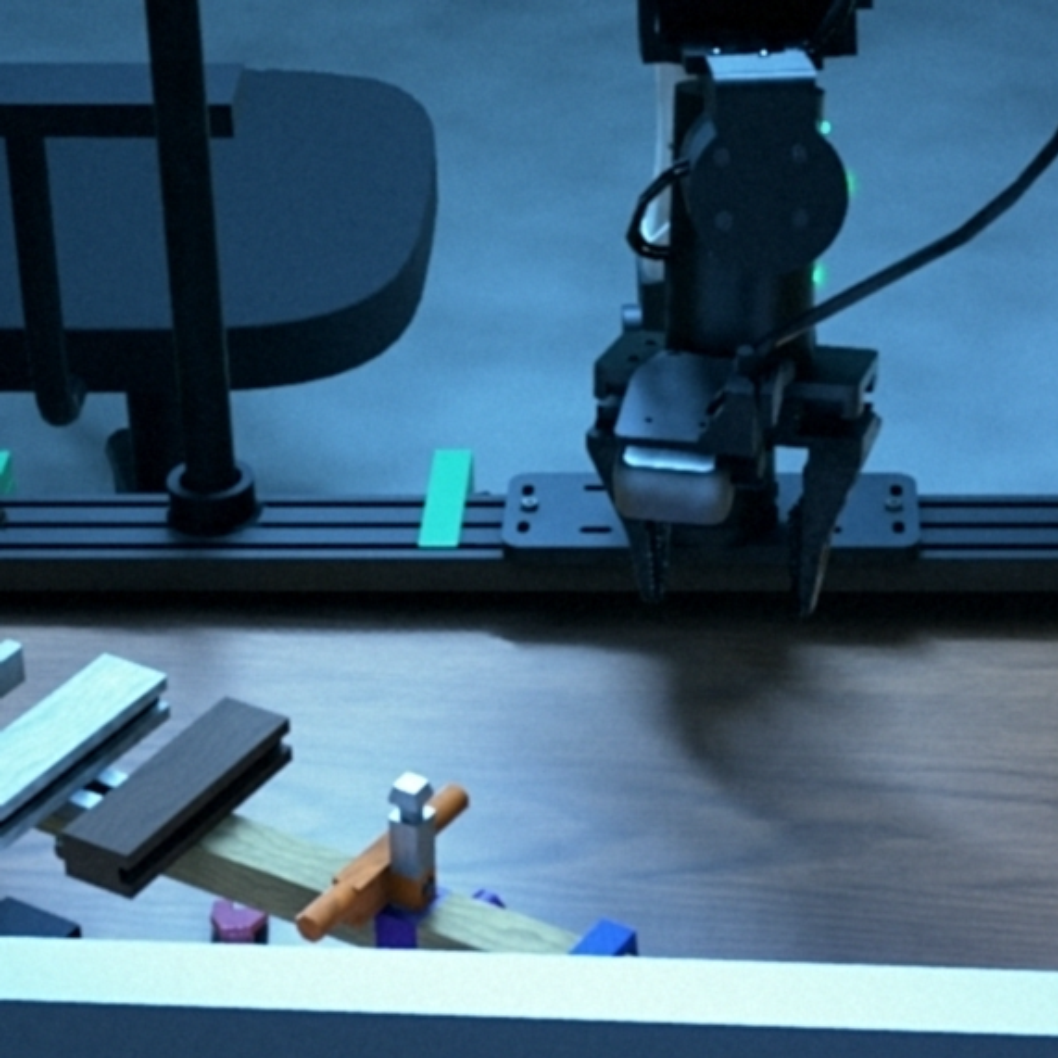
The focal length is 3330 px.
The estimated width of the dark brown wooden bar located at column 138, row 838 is 1.4 in.
